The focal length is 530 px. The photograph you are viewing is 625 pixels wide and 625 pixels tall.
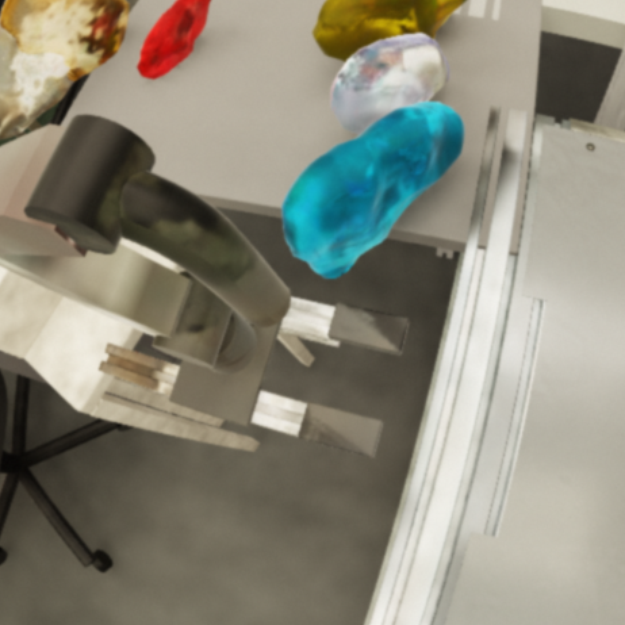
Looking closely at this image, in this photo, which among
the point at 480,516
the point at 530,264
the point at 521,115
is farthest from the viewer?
the point at 521,115

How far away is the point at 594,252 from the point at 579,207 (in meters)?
0.048

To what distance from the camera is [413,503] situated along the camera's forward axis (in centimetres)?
41.4

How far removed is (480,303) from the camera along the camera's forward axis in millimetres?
454

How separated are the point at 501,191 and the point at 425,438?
24.4cm

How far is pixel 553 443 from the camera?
0.404m

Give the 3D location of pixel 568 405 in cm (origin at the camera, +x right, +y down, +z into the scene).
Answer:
(21.5, 8.1, 41.1)

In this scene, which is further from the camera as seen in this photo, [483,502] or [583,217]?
[583,217]

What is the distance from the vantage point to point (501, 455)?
0.412 m

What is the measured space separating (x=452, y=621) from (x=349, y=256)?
1.054 feet

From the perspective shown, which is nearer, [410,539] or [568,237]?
[410,539]

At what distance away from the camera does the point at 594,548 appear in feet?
1.214

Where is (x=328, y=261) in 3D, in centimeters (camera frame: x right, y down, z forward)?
(1.3, -4.3, 45.1)

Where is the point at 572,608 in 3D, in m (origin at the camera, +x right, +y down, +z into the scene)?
(0.210, 0.248, 0.358)

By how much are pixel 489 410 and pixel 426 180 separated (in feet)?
0.658

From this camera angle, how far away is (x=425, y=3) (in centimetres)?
48.3

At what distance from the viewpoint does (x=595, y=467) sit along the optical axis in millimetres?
390

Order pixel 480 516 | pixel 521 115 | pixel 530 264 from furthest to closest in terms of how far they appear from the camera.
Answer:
pixel 521 115 → pixel 530 264 → pixel 480 516

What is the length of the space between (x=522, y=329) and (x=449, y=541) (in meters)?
0.192

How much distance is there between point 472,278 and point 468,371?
0.292 feet

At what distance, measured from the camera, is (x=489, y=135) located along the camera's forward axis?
0.503 m

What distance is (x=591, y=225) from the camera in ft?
1.486
